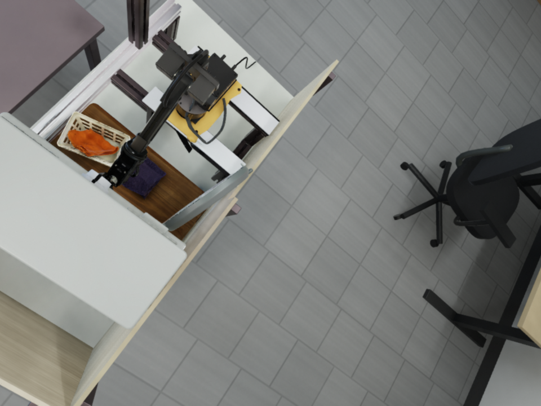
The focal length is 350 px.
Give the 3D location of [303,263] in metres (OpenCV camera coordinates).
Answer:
(0.202, 0.367, 2.113)

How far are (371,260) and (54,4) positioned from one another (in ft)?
6.766

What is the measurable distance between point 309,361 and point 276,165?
1.193 m

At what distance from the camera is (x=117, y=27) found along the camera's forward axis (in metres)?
1.848

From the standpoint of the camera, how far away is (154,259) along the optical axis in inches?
21.57

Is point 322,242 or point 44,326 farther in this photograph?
point 322,242

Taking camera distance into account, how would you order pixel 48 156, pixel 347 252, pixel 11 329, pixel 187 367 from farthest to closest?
pixel 347 252, pixel 187 367, pixel 11 329, pixel 48 156

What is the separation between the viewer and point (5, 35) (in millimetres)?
1028

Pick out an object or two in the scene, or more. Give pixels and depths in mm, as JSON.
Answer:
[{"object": "orange cloth", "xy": [83, 141], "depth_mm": 932}, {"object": "washing machine door", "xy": [219, 189], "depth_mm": 738}, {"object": "white plastic basket", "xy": [112, 157], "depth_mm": 981}]

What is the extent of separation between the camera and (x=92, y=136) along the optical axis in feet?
3.079

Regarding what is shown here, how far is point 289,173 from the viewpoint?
2131mm

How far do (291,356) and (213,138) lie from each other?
1.545m

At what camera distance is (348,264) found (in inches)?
87.58

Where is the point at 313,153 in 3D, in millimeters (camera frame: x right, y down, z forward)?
(275, -317, 2204)

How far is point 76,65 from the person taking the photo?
176.2 cm

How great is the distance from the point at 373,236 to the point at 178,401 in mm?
1507

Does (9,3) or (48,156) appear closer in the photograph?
(48,156)

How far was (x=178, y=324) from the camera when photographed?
182.9 centimetres
